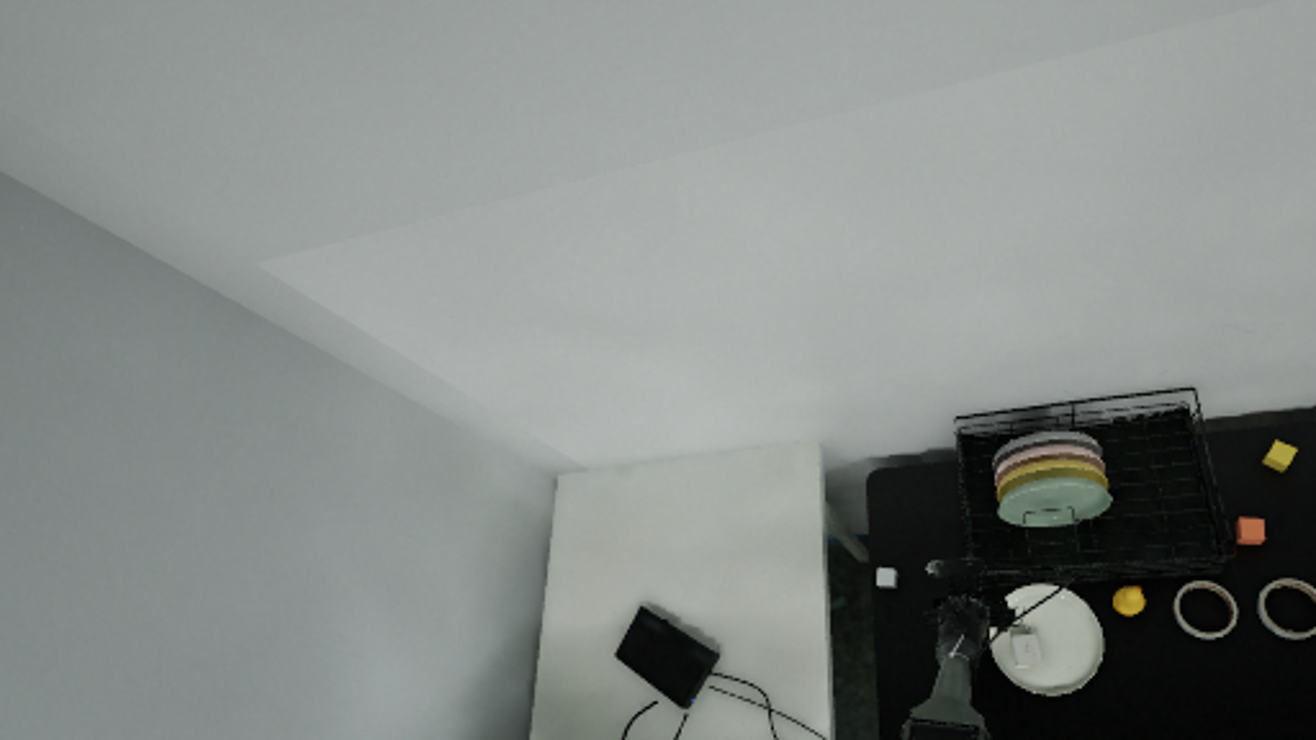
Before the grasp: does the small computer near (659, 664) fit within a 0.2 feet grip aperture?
no
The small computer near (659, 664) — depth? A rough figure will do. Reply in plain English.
From the lens, the small computer near (659, 664) is about 5 feet away.
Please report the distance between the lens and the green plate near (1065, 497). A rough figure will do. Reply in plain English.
The z-distance from the camera to the green plate near (1065, 497) is 4 feet.
